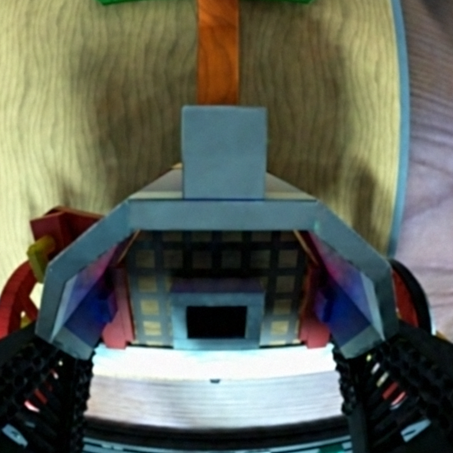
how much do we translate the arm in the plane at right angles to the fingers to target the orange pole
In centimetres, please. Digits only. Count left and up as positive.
[-0.2, 8.7]
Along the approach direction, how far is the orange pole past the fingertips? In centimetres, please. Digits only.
2.0
